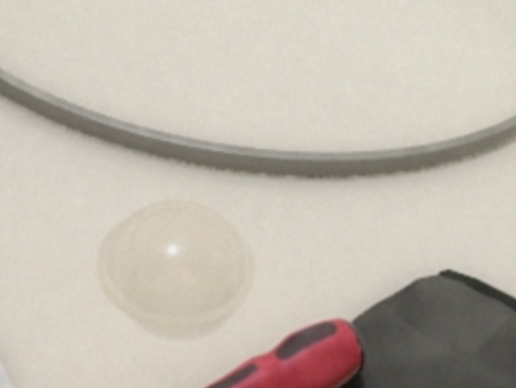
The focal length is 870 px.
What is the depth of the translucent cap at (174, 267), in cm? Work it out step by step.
True span ~ 5.1 cm
Opposite edges: (126, 316), (226, 216)
Apparent span = sqrt((226 - 126)**2 + (316 - 216)**2) = 141 px
Distance from the camera = focal length * true span / apparent span = 870 * 5.1 / 141 = 31.5 cm
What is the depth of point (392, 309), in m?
0.338
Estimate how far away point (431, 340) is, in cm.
32.8
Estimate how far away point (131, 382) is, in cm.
30.1
